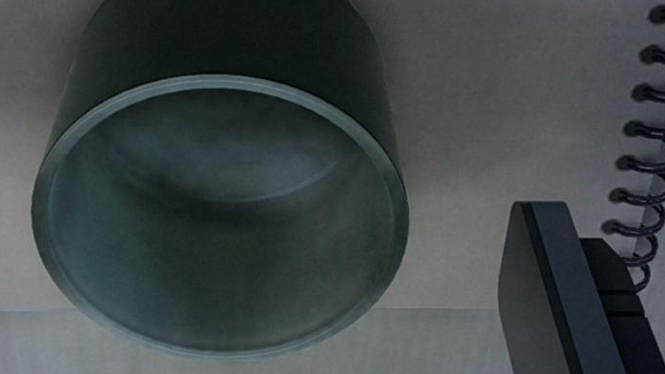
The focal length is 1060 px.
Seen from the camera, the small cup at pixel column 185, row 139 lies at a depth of 7.5 in.
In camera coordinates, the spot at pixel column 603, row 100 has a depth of 7.7 in.
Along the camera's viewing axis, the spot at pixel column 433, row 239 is 8.5 in out.
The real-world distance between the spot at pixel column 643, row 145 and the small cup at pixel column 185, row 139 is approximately 3.4 in.
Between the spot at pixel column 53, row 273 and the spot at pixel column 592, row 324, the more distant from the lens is the spot at pixel column 53, row 273.
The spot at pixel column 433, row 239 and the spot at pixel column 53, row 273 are 3.3 in apart.
